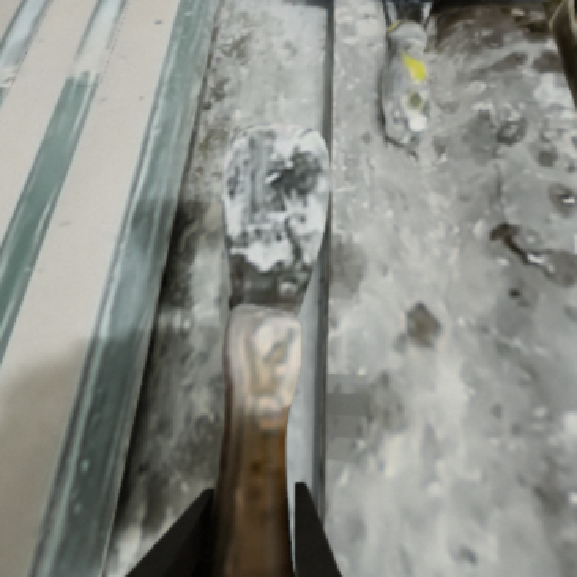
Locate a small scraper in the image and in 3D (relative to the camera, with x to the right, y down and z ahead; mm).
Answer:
(257, 202), at (-11, -35, 111)

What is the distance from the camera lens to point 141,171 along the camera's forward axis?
192 millimetres

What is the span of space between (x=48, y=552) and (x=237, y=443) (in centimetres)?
13.8

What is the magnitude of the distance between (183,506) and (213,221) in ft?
0.537

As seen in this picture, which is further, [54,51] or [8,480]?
[54,51]

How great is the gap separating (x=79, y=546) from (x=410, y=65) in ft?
1.065

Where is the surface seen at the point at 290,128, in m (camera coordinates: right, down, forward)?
(0.002, -0.070, 0.118)

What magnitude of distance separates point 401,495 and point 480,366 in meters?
0.077

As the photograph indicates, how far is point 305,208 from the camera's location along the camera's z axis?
107mm

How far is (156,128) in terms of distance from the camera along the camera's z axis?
0.652 feet

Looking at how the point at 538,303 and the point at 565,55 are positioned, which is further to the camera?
the point at 565,55

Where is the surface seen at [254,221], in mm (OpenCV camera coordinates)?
(-12, -27, 109)

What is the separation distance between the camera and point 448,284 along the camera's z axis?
17.6 cm

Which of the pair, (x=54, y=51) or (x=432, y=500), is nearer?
(x=432, y=500)

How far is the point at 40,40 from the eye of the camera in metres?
0.216

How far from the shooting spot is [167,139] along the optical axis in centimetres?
19.9

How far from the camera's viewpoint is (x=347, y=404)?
0.521ft

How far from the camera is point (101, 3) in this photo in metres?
0.221
